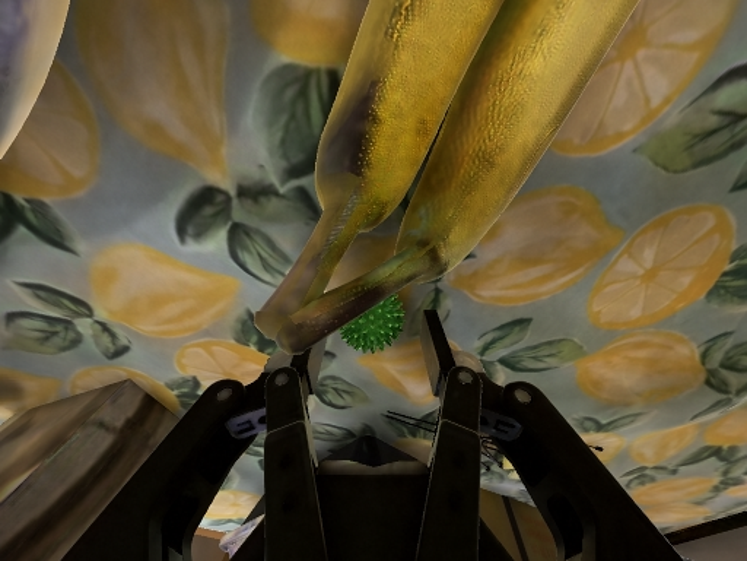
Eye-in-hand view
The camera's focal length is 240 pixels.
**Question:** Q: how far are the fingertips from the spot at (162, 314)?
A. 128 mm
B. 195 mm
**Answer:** A

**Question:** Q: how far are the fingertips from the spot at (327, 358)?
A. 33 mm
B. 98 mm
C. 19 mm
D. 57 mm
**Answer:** D

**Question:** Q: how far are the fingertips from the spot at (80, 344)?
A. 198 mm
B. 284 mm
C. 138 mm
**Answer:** A

